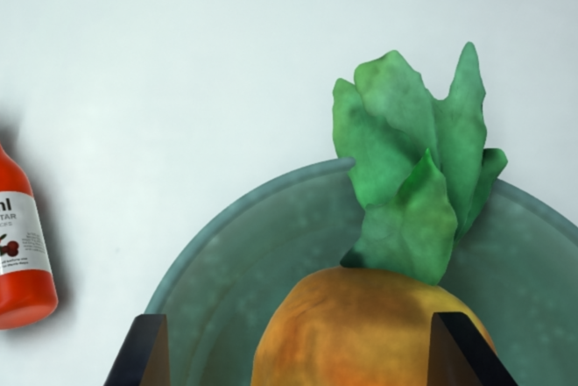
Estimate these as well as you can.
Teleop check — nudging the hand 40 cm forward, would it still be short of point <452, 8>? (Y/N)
N
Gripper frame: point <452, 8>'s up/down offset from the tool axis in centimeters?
up 8.6 cm
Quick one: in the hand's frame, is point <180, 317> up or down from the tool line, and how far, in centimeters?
down 2.1 cm
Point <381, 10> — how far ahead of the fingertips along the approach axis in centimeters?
23.8 cm
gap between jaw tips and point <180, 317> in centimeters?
7.4 cm
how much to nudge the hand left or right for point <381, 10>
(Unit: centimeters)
right 6.0 cm
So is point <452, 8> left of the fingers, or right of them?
right
